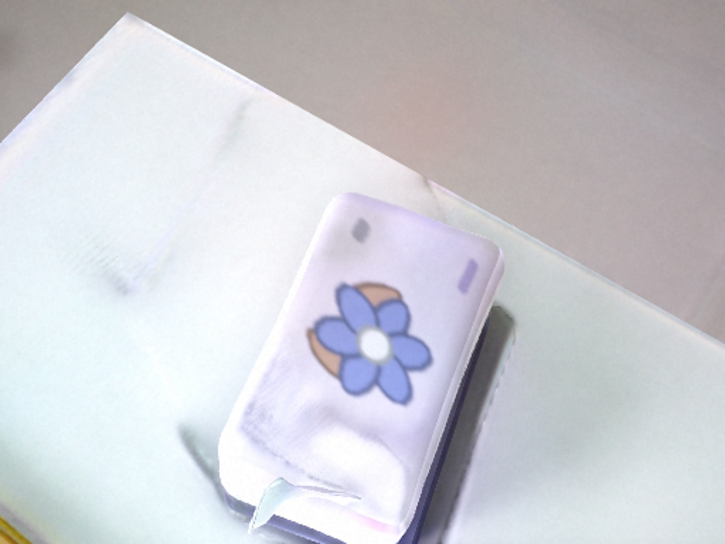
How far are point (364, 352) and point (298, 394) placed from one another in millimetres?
26

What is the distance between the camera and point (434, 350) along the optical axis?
0.43 metres

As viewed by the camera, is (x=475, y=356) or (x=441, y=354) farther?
(x=475, y=356)

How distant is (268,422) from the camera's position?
16.34 inches

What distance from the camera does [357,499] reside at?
411mm

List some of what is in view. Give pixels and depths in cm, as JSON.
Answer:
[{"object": "tissue pack", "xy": [390, 318], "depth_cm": 43.6}]

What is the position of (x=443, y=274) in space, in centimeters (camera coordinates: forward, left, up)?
(44.5, -2.7, -0.1)

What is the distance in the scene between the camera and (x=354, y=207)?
1.495 feet

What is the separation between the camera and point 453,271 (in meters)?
0.45

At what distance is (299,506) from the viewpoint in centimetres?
41.9

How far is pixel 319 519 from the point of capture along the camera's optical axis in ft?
1.39

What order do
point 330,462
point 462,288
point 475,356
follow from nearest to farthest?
point 330,462 < point 462,288 < point 475,356

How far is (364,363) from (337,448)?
1.18 inches

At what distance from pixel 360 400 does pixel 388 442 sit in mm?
16

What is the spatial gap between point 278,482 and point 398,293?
0.286 feet

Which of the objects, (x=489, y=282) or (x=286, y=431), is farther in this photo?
(x=489, y=282)

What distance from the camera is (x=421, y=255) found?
446mm

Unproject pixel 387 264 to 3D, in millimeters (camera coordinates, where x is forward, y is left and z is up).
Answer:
(444, -8, 3)
